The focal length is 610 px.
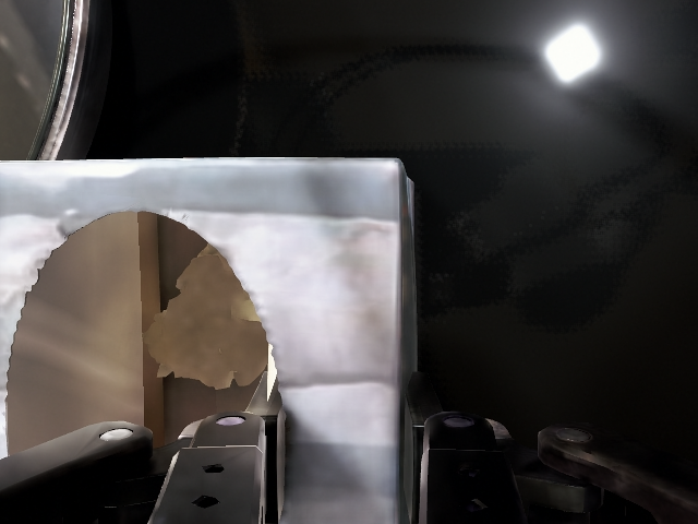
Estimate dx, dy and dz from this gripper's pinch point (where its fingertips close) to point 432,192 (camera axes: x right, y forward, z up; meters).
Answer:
(0.035, 0.095, 0.065)

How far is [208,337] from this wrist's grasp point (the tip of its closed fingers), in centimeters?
8.5

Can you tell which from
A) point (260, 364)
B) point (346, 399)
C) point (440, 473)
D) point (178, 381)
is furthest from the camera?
point (178, 381)

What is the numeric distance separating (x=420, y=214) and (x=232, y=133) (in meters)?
0.086

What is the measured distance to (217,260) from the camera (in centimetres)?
22.4

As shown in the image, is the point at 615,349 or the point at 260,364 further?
the point at 615,349

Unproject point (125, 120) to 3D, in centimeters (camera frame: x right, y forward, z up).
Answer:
(-9.6, 26.1, 6.1)

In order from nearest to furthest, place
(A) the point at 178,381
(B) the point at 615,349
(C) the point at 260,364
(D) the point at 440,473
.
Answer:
(D) the point at 440,473, (C) the point at 260,364, (B) the point at 615,349, (A) the point at 178,381

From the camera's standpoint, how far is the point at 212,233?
0.413 feet

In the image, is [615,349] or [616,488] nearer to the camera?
[616,488]

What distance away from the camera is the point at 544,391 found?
249 millimetres

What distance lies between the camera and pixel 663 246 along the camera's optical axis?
0.238 m

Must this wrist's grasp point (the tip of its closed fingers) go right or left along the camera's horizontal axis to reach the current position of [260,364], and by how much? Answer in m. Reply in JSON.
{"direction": "left", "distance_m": 0.031}

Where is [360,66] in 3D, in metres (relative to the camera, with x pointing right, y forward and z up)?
(0.005, 0.247, 0.080)

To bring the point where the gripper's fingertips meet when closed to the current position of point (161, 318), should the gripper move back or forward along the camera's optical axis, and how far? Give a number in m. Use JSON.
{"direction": "forward", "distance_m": 0.081}

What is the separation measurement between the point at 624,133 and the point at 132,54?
0.204m

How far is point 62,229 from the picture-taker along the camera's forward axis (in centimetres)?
13.0

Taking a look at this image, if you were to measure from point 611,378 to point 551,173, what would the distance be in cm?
8.6

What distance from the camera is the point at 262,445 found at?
9.7cm

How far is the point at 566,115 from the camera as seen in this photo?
9.39 inches

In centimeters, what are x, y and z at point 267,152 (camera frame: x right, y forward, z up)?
(-3.4, 25.5, 4.6)

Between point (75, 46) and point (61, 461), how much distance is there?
0.132 metres

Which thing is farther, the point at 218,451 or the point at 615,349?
the point at 615,349

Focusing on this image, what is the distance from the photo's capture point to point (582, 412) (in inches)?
9.76

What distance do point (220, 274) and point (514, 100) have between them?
0.435 ft

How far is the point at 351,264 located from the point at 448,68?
14.8 centimetres

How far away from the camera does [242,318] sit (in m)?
0.223
